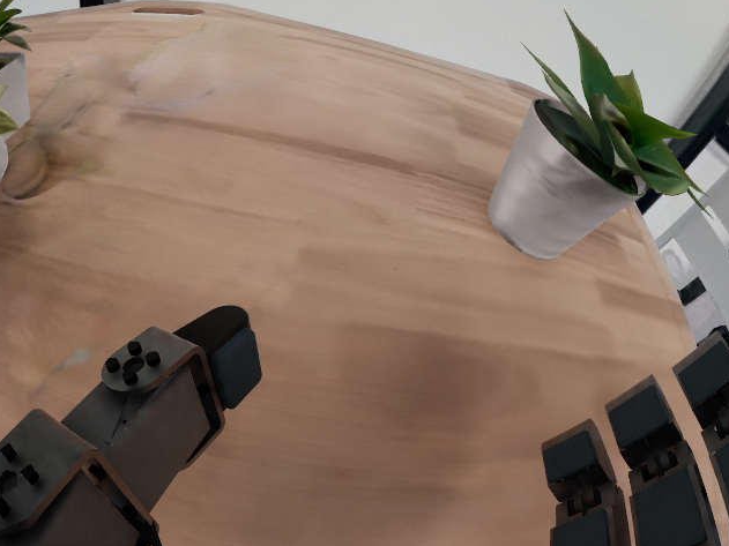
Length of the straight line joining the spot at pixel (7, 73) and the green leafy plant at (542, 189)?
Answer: 42.6 cm
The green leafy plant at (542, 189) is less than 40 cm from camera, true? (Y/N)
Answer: Y
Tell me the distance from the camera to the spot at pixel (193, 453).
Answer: 9.5 cm
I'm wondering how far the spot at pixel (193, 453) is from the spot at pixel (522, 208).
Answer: 25.1 cm
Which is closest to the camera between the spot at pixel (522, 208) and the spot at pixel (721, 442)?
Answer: the spot at pixel (721, 442)
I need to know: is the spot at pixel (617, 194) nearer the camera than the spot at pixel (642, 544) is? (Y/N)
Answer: N
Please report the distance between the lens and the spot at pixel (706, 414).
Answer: 8.8 cm
